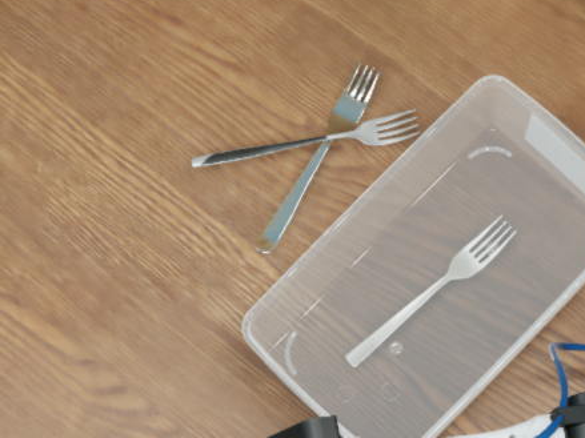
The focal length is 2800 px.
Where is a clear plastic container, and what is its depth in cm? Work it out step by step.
Pixel: (351, 269)
Opposite edges: (310, 407), (575, 134)
Apparent size = √((575 - 310)² + (407 - 134)²) = 380 px
Actual size ≈ 32.2 cm
Distance from the camera = focal length × actual size / apparent size = 2800 × 32.2 / 380 = 237.3 cm
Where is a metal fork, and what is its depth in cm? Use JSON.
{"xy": [361, 133], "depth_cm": 244.3}
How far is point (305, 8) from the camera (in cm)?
248.6
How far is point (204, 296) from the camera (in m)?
2.402
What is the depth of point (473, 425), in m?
2.363
